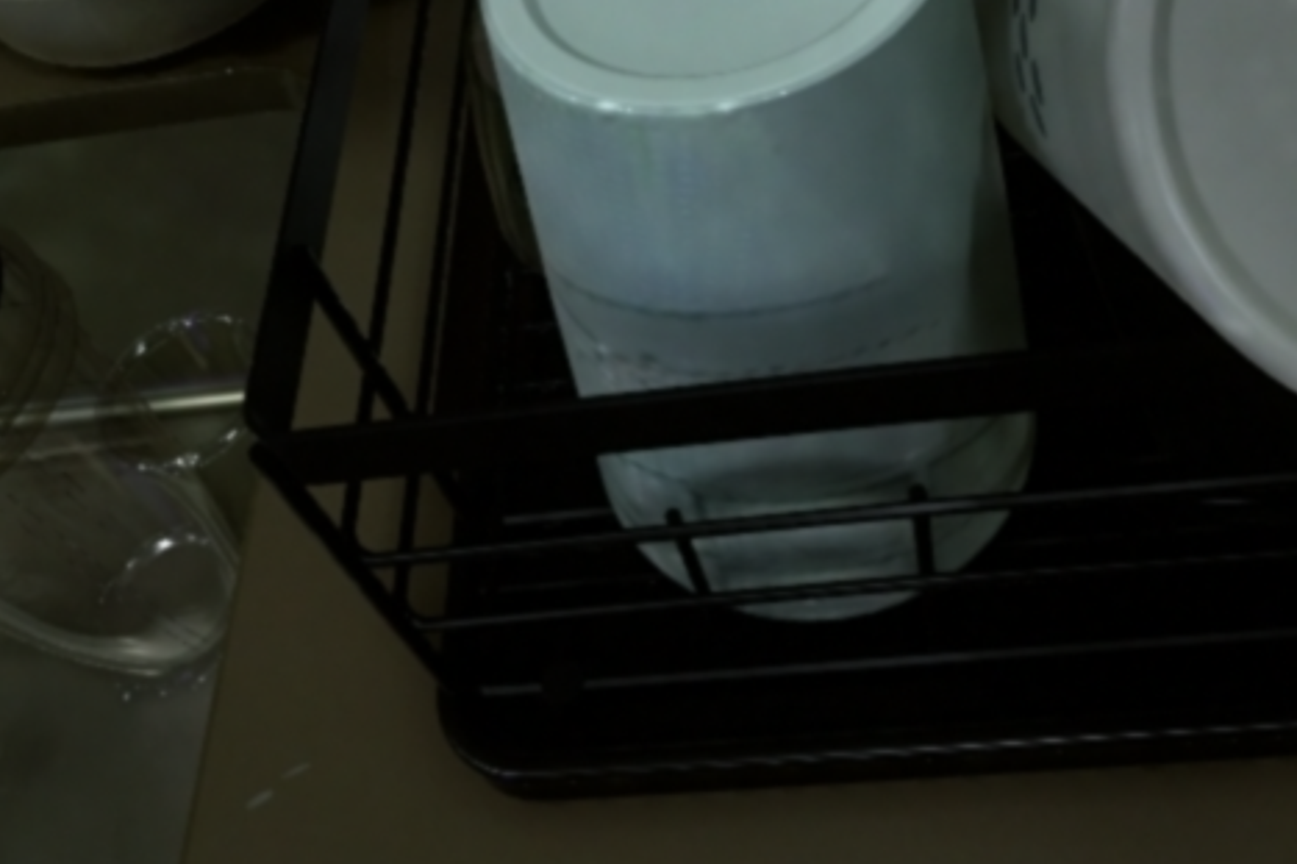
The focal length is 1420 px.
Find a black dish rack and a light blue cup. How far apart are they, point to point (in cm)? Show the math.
Black dish rack: at (565, 632), depth ≈ 29.9 cm
Light blue cup: at (676, 123), depth ≈ 18.2 cm
Offset in the image plane ≈ 10.1 cm
Depth offset = 29.9 - 18.2 = 11.7 cm
Total distance = √(offset in the image plane² + depth offset²) = √(10.1² + 11.7²) = 15.5 cm
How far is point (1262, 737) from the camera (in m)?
0.247
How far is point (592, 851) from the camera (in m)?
0.274
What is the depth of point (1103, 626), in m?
0.276
